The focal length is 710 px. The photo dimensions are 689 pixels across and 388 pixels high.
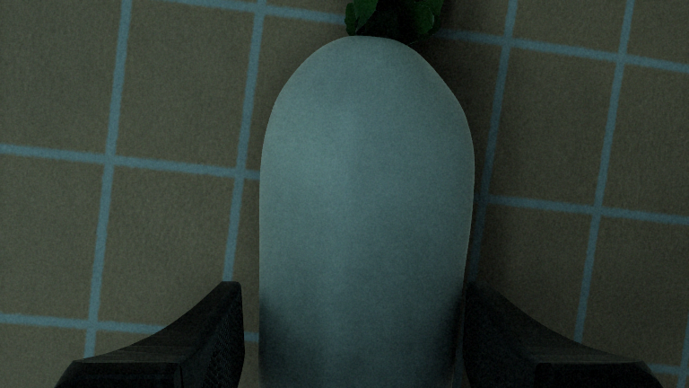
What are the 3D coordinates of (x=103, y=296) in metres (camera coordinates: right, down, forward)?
(-0.074, 0.031, 0.217)

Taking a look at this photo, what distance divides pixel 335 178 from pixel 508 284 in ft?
0.292

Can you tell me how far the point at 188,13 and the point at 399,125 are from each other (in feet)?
0.269

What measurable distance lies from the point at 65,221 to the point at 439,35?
5.02 inches

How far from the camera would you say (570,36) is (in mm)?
227

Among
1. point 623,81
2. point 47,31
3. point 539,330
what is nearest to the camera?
point 539,330

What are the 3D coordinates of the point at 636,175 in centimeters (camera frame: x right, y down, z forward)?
(9.6, -0.6, 23.4)

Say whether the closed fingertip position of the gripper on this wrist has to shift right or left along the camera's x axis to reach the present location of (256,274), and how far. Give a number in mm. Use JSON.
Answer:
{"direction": "left", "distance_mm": 30}

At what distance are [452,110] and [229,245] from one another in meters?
0.083

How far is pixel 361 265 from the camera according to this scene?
173 millimetres

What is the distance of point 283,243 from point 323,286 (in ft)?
0.049

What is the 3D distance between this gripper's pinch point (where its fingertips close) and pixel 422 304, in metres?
0.029

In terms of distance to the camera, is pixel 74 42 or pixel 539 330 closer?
pixel 539 330

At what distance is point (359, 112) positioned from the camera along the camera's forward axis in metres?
0.170

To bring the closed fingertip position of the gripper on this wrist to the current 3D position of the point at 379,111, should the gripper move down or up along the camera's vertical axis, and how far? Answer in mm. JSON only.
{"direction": "up", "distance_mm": 55}

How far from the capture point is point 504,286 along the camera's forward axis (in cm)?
23.2

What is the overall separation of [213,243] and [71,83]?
0.064 metres

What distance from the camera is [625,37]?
0.753ft

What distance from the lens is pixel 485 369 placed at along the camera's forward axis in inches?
6.94

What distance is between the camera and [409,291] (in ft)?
0.580

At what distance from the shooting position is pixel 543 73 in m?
0.227

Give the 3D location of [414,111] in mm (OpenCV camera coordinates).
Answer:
(17, -20, 174)

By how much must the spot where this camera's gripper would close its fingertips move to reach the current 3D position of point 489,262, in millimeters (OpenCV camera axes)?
(44, -13, 29)

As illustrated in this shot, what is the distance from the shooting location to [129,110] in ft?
0.699

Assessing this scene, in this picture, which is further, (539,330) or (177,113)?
(177,113)

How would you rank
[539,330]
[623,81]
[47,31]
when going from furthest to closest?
[623,81] > [47,31] > [539,330]

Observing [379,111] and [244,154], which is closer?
[379,111]
